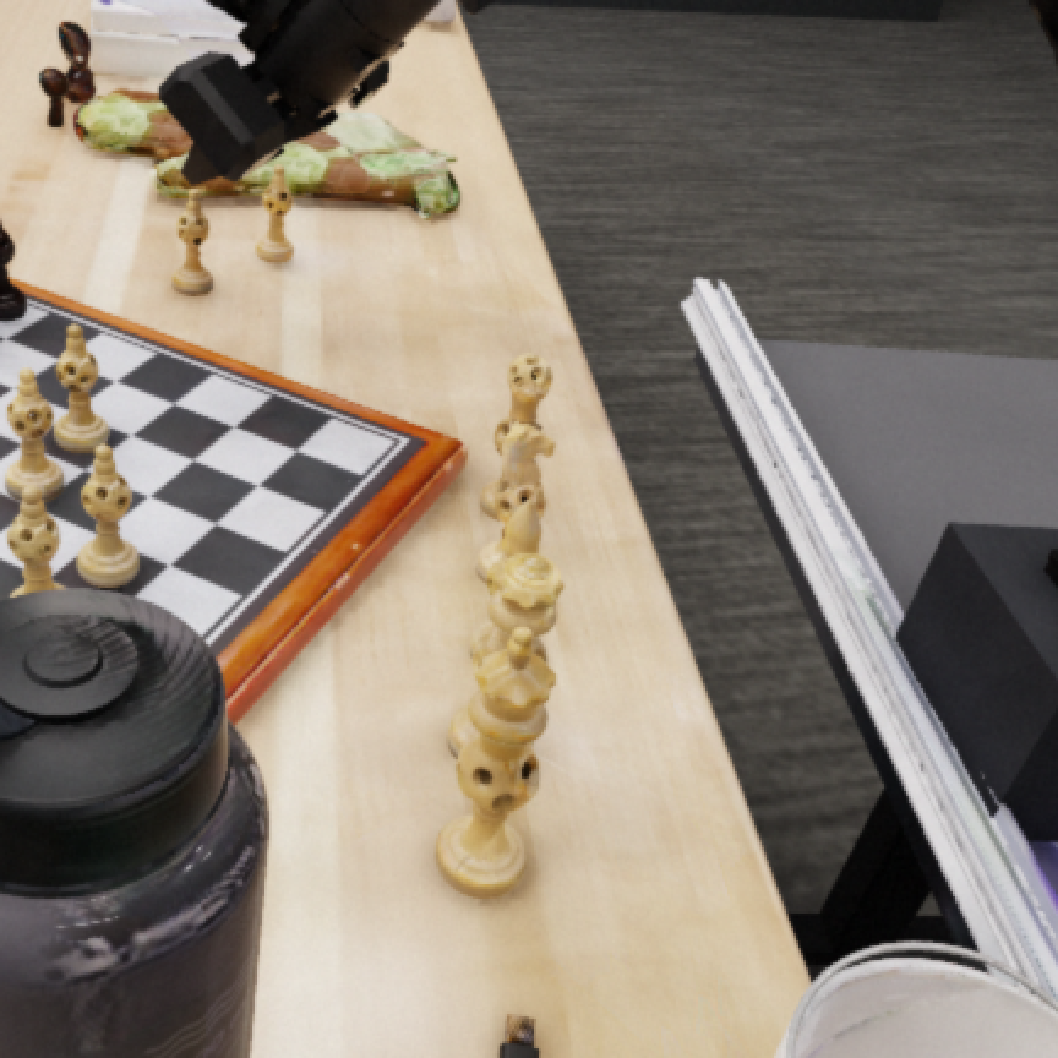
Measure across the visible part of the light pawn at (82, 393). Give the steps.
Actual size ~ 6.6 cm
Edge pixels: (82, 328), (82, 453)
Apparent size = 453 - 328 = 125 px
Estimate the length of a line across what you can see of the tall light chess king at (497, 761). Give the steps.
Actual size ~ 3.0 cm
Edge pixels: (458, 756), (539, 768)
Apparent size = sqrt((539 - 458)**2 + (768 - 756)**2) = 82 px
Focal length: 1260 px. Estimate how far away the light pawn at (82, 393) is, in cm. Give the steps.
Depth = focal length * actual size / apparent size = 1260 * 6.6 / 125 = 66.5 cm
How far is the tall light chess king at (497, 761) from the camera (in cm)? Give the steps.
Depth = focal length * actual size / apparent size = 1260 * 3.0 / 82 = 46.1 cm
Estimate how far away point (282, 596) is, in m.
0.58
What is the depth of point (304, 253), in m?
0.92
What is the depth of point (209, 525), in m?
0.62
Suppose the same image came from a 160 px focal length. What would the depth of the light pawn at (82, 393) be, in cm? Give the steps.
Depth = focal length * actual size / apparent size = 160 * 6.6 / 125 = 8.4 cm
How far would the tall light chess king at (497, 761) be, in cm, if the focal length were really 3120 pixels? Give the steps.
Depth = focal length * actual size / apparent size = 3120 * 3.0 / 82 = 114.1 cm
